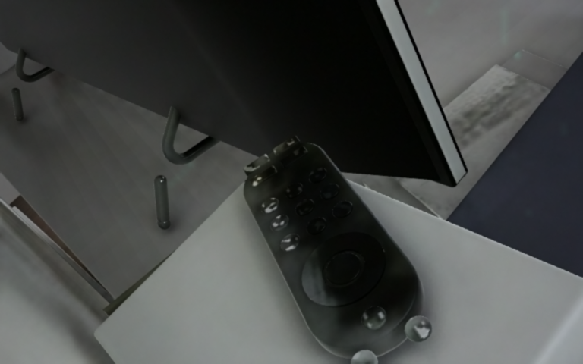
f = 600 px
Prompt: I want to know how far the black remote near (371, 308) is from the camera. Use inches.
Response: 7.0 in or so.

Prompt: Measure the point at (541, 63) to the black remote near (371, 308), straight line. Use inches.
Response: Somewhere around 13.5 in.

Prompt: If I'm looking through this camera, how far away is the point at (11, 162) in inches?
Response: 30.9 in.

Prompt: Straight-line distance, the point at (556, 347) to the point at (57, 232) in inches?
Response: About 21.5 in.

